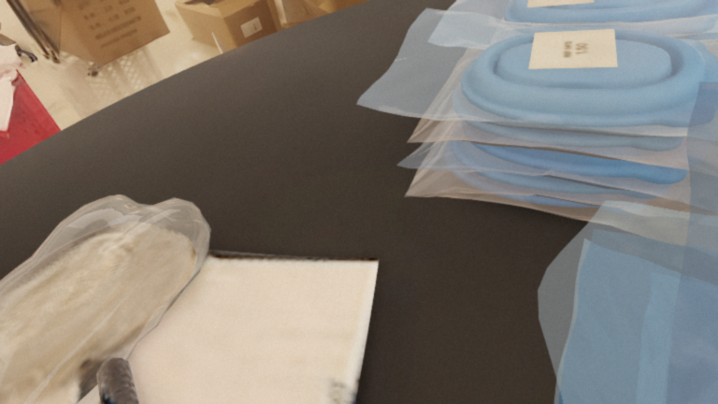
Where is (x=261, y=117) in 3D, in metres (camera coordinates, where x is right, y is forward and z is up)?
(-0.093, 0.440, 0.080)

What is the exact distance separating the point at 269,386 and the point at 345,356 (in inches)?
1.57

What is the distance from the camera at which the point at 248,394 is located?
9.00 inches

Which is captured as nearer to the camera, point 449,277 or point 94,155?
point 449,277

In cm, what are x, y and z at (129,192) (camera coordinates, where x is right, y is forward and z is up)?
(-19.3, 39.0, 0.8)

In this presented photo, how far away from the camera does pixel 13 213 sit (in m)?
0.402

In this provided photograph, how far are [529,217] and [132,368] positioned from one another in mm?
243

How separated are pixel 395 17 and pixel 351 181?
0.303 m

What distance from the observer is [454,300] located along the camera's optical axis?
0.811 feet

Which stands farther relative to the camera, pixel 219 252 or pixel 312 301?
pixel 219 252

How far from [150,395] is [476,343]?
0.169 metres

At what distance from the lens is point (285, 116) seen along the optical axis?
0.432 m

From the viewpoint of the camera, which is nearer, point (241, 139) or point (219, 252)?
point (219, 252)

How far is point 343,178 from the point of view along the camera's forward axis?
345mm

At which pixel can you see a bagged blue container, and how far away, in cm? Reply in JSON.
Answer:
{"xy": [650, 97], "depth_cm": 22.4}

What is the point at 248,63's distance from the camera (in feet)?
1.783

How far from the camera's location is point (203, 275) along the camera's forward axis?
0.296 metres

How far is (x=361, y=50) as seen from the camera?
50.5 cm
